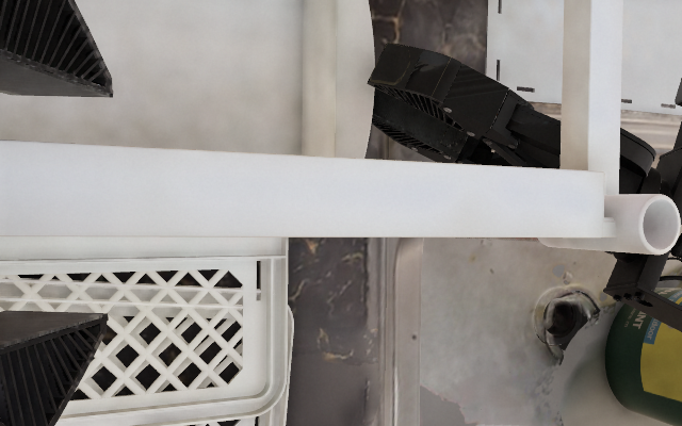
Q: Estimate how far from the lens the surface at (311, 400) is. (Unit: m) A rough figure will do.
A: Close to 0.54 meters.
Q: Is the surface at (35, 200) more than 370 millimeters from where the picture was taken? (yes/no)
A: No
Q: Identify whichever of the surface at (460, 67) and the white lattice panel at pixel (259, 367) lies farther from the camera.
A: It would be the white lattice panel at pixel (259, 367).
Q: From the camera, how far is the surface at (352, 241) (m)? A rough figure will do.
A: Maybe 0.56 meters.
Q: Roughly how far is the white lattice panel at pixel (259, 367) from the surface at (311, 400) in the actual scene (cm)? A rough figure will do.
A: Around 5 centimeters.
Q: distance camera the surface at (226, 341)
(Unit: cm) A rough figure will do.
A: Roughly 52 centimeters from the viewpoint.
